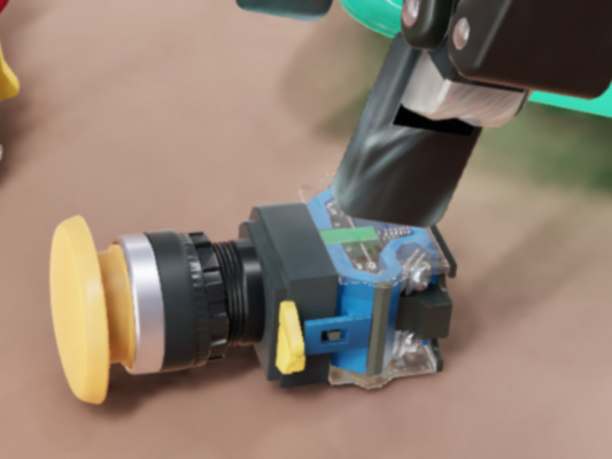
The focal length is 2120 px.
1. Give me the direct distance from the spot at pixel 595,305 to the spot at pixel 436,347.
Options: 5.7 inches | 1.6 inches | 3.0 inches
1.6 inches
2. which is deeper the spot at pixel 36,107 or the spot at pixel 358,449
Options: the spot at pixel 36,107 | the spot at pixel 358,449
the spot at pixel 36,107
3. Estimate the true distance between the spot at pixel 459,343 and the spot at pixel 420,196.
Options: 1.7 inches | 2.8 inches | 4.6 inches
2.8 inches
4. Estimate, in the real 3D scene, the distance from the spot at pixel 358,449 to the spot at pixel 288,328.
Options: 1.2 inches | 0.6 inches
1.2 inches
